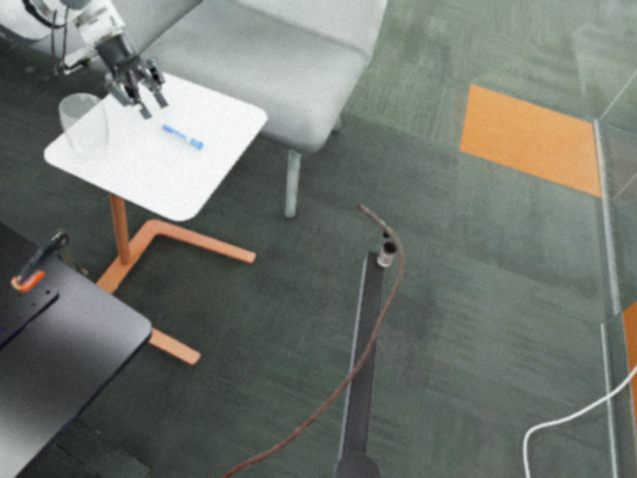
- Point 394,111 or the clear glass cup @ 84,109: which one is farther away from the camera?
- Point 394,111 is farther.
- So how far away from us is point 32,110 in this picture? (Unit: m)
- Close to 2.02 m.
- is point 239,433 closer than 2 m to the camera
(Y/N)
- Y
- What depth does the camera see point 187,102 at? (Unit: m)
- 1.26 m.
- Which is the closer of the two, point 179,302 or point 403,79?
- Pretty sure it's point 179,302.
